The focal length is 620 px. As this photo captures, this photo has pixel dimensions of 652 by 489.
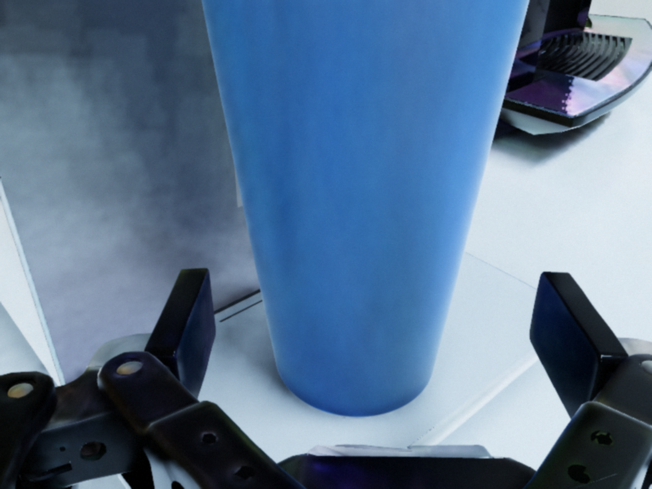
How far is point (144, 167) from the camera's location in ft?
0.673

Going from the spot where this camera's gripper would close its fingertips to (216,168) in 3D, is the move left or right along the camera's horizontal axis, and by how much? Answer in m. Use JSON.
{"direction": "left", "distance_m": 0.052}

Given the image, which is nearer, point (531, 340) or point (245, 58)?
point (245, 58)

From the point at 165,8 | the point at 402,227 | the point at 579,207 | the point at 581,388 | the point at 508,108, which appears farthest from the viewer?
the point at 508,108

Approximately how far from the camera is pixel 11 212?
0.183 m

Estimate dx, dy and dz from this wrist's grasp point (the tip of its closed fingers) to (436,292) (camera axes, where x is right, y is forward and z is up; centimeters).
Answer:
(2.1, 1.1, -0.6)

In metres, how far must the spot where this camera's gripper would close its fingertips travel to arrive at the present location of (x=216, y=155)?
0.081

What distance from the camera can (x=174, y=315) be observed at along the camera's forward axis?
136 mm

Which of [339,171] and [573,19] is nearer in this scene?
[339,171]

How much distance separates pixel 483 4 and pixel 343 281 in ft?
0.257

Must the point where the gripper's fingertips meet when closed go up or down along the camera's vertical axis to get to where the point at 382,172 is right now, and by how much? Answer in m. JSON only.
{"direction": "up", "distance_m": 0.026}

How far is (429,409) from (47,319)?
13.2 cm

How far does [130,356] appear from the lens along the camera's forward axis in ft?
0.391

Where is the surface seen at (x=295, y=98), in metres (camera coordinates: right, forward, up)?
(-0.007, 0.140, 0.033)

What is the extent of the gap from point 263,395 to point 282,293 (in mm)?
50

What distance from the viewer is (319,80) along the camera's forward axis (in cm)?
13.6

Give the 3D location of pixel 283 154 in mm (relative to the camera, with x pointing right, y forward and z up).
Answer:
(-10, 152, 22)

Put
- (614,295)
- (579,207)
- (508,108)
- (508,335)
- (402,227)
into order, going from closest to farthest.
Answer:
(402,227) < (508,335) < (614,295) < (579,207) < (508,108)

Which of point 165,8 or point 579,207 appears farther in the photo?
point 579,207

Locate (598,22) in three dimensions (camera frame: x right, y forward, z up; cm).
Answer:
(24.9, 56.6, 20.3)

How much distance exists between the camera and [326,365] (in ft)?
0.641

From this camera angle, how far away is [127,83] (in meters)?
0.189

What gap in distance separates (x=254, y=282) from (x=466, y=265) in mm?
97

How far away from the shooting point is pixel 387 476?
0.097 m

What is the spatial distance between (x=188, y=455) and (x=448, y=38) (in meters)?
0.097

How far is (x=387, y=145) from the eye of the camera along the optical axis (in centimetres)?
14.4

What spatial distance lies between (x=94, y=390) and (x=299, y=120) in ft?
0.239
